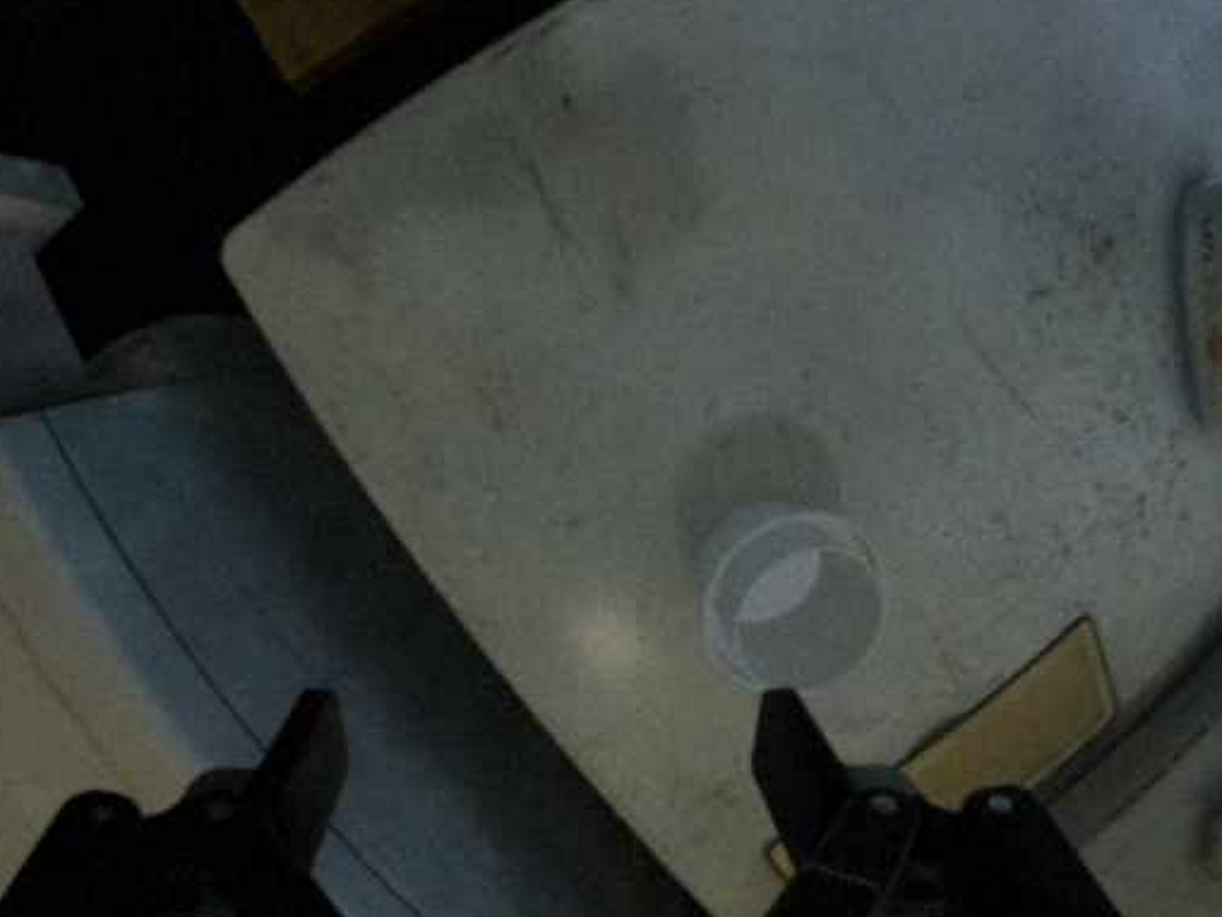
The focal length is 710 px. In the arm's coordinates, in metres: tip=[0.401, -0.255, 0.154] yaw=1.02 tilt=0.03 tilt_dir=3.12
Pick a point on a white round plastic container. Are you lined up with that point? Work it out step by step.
White round plastic container: at (771, 603)
Where the gripper would land: (550, 517)
Error right in the picture ~ 0.098 m
Error up in the picture ~ -0.041 m
Picture right, in the arm's axes = (cos(yaw), sin(yaw)) = (cos(1.02), sin(1.02)) = (0.523, 0.852)
Picture up, in the arm's axes = (-sin(yaw), cos(yaw)) = (-0.852, 0.523)
Move = error right * picture right + error up * picture up = 0.098 * (0.523, 0.852) + (-0.041) * (-0.852, 0.523) = (0.086, 0.062) m
Goal = tip + move = (0.401, -0.255) + (0.086, 0.062) = (0.487, -0.193) m
Length of the move = sqrt(0.086**2 + 0.062**2) = 0.106 m
Lined up (within 0.02 m)? 0.106 >= 0.02, so no
